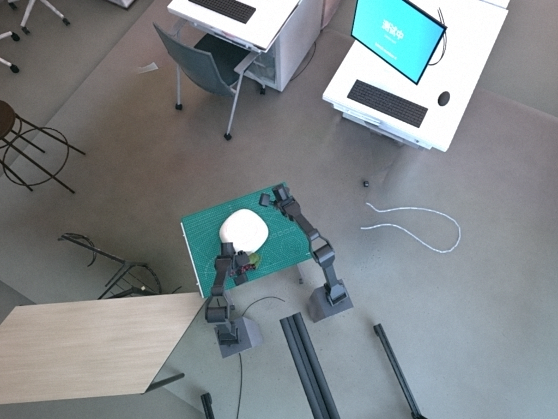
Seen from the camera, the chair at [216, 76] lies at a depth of 2.3 m.
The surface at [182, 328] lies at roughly 1.7 m from the camera.
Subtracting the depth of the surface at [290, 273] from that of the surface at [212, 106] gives 0.5 m.
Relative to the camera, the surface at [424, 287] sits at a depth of 2.5 m.
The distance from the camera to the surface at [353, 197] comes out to 2.7 m.
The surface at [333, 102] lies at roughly 2.1 m from the camera.
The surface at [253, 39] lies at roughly 2.2 m from the camera.
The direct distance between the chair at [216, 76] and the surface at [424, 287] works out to 2.0 m.
